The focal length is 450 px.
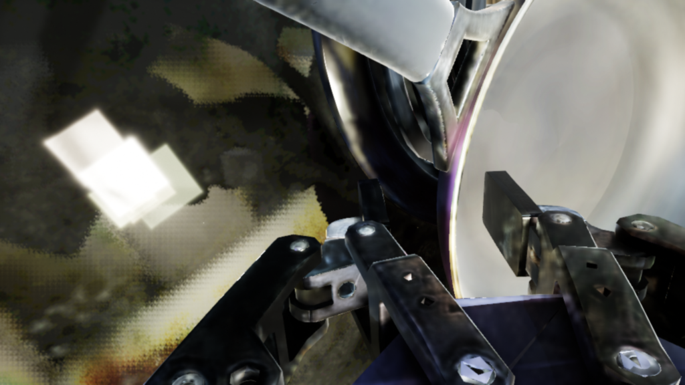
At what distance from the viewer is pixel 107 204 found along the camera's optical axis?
0.473ft

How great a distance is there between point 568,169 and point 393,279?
0.610 feet

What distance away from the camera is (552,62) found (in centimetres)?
20.9

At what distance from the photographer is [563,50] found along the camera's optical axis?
210 mm

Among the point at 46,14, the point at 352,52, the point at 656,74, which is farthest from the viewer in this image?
the point at 656,74

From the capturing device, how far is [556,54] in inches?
8.19

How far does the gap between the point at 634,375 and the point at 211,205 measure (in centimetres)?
13.3

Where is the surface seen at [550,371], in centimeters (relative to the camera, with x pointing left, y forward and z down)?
(-3.6, 7.8, 3.1)

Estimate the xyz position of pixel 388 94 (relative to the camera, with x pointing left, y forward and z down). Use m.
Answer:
(-0.018, 0.175, -0.038)

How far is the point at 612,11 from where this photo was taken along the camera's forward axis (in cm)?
21.8

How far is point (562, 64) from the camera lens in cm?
21.2

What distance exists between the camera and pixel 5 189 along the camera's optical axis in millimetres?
128

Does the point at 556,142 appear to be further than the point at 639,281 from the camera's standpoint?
Yes

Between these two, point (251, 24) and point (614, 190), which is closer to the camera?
point (251, 24)

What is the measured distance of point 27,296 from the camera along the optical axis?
14.0cm

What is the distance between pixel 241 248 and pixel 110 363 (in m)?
0.060

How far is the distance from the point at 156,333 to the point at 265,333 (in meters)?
0.090
